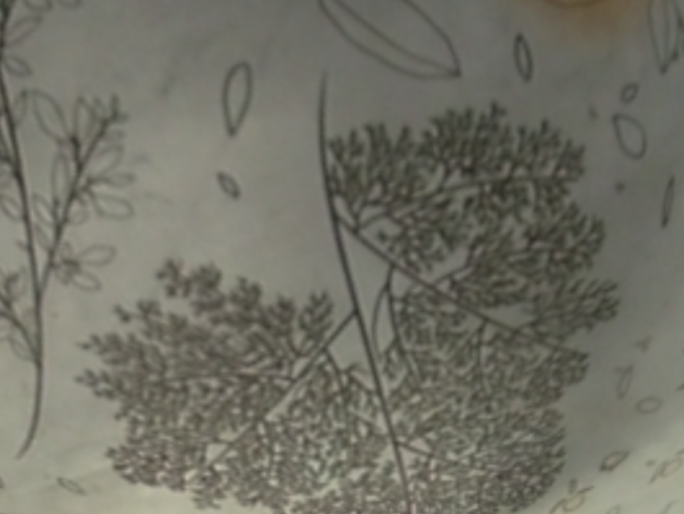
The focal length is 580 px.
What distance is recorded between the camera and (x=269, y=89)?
6.8cm

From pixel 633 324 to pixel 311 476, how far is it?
0.211 ft

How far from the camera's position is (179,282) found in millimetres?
78

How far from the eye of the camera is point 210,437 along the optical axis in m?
0.092

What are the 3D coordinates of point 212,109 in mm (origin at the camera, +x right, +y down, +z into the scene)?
(-15, -18, 68)

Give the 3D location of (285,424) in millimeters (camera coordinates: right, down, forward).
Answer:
(-9, 28, 93)

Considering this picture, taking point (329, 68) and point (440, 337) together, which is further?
point (440, 337)

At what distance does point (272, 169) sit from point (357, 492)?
0.065m

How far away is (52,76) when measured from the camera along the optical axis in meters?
0.062

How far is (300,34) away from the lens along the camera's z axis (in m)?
0.066

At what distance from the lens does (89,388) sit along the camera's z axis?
0.083m

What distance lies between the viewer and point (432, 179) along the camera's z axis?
3.04 inches

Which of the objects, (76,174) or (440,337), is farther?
(440,337)

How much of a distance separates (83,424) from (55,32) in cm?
6.2

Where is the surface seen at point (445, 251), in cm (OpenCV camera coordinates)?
(1.5, -0.1, 8.3)

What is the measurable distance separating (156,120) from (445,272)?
1.78 inches

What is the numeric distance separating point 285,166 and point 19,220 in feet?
0.119

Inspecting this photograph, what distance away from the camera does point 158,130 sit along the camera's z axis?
68mm

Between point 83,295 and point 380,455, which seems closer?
point 83,295

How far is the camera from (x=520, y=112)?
7.5 cm
